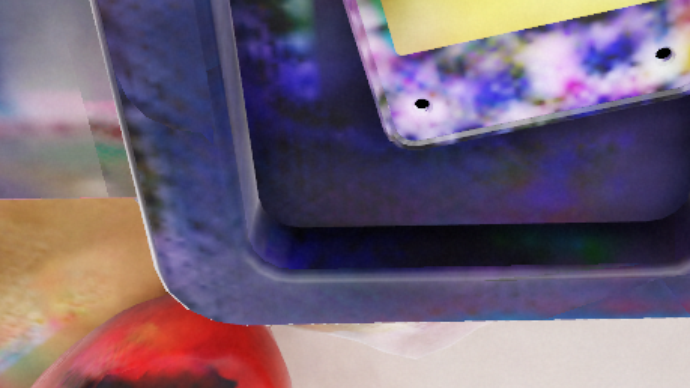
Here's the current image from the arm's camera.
30 cm — is the surface at x=387, y=9 closer than that to the camera?

Yes.

Which of the surface at x=63, y=318 or the surface at x=550, y=72 is the shorter distance from the camera? Reply in plain English.

Weighing the surface at x=63, y=318 against the surface at x=550, y=72 for camera distance, the nearer is the surface at x=550, y=72.

Next: the surface at x=127, y=235 or the surface at x=338, y=50, which is closer to the camera? Reply in plain English.

Of the surface at x=127, y=235 and the surface at x=338, y=50, the shallower in depth is the surface at x=338, y=50.

